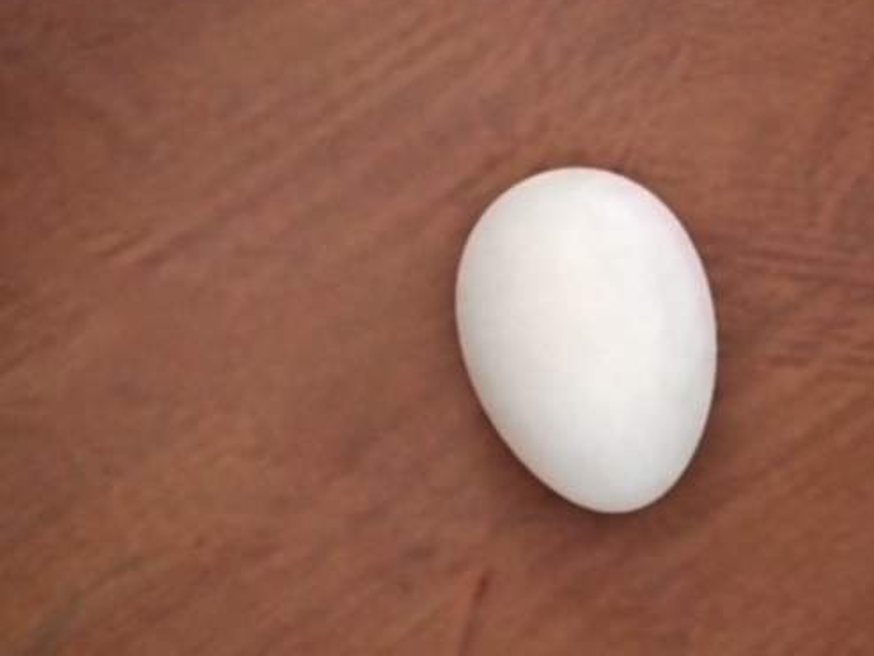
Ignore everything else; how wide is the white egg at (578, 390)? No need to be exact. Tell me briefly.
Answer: roughly 4 cm
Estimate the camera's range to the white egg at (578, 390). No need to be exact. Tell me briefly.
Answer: Roughly 41 cm from the viewpoint.
